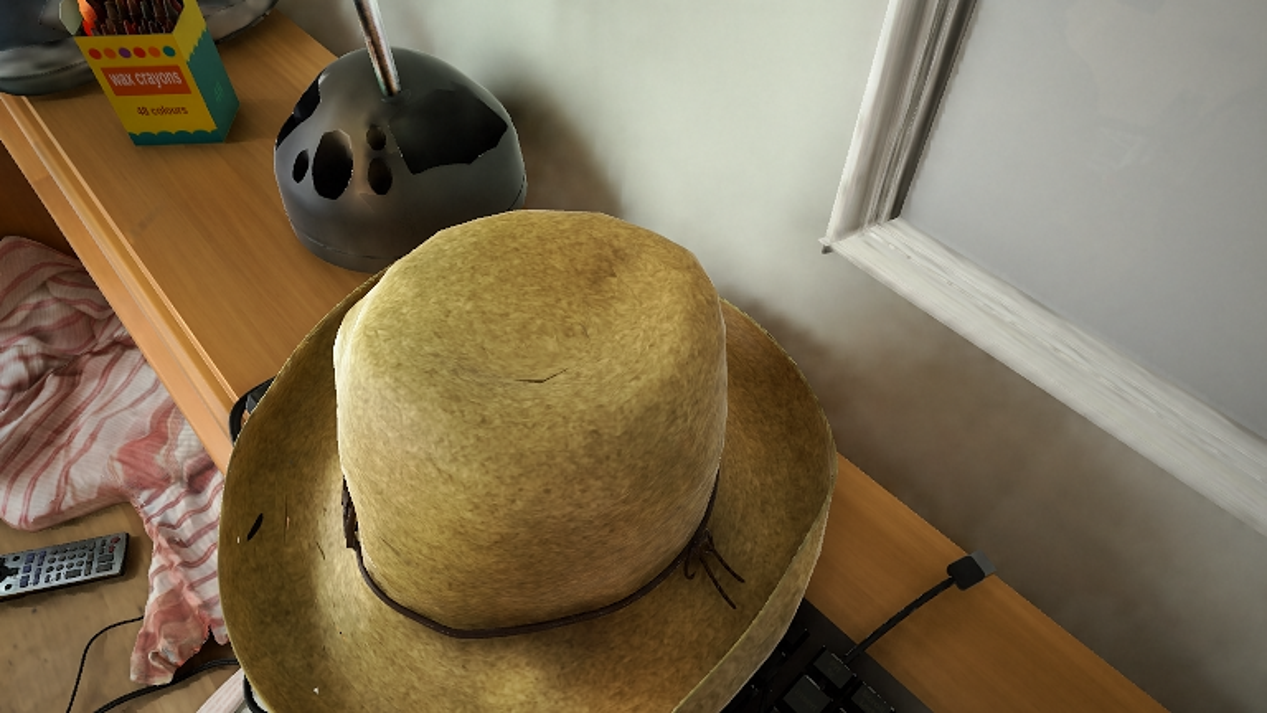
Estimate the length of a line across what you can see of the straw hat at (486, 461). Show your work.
Actual span ≈ 29.5 cm
Edge pixels: (229, 461), (837, 461)
Apparent span = 837 - 229 = 608 px
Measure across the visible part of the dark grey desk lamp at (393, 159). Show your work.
Actual span ≈ 15.1 cm
Edge pixels: (316, 256), (463, 72)
Apparent span = sqrt((463 - 316)^2 + (256 - 72)^2) = 236 px
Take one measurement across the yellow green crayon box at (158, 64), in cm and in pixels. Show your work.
Actual span ≈ 8.2 cm
Edge pixels: (103, 88), (214, 41)
Apparent span = sqrt((214 - 103)^2 + (88 - 41)^2) = 121 px
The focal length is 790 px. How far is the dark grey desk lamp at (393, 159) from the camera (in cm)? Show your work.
Depth = focal length * actual span / apparent span = 790 * 15.1 / 236 = 50.5 cm
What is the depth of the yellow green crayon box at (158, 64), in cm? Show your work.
Depth = focal length * actual span / apparent span = 790 * 8.2 / 121 = 53.5 cm
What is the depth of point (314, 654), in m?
0.354
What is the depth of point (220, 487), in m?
0.865
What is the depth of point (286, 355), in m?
0.468
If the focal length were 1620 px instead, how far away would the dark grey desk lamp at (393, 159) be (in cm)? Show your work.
Depth = focal length * actual span / apparent span = 1620 * 15.1 / 236 = 103.7 cm
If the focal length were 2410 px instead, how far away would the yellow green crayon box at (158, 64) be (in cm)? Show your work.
Depth = focal length * actual span / apparent span = 2410 * 8.2 / 121 = 163.3 cm
